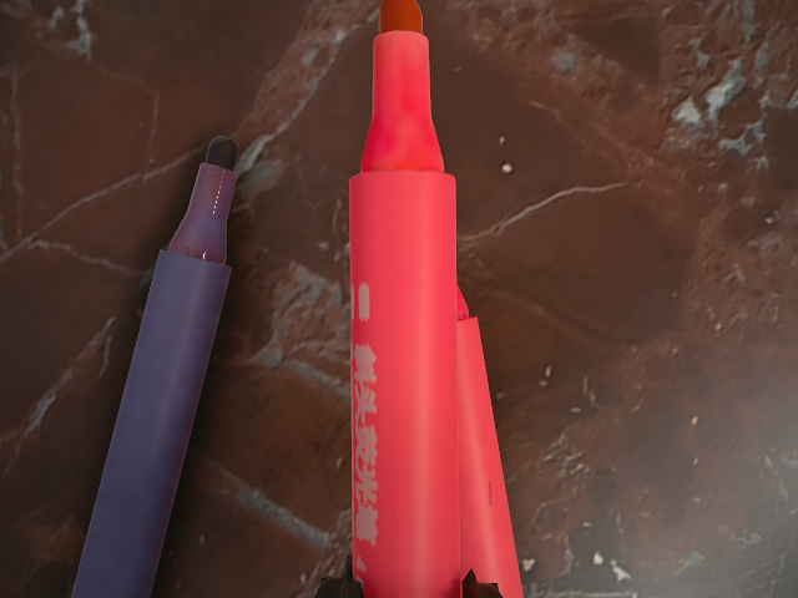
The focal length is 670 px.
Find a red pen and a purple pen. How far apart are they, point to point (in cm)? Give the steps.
Red pen: pixel (404, 553), depth ≈ 8.6 cm
Purple pen: pixel (165, 346), depth ≈ 13.1 cm
Offset across the image ≈ 5.2 cm
Depth offset = 13.1 − 8.6 = 4.5 cm
Distance = √(offset across the image² + depth offset²) = √(5.2² + 4.5²) = 6.9 cm
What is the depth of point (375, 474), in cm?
8.7
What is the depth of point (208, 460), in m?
0.147
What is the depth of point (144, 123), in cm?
14.7
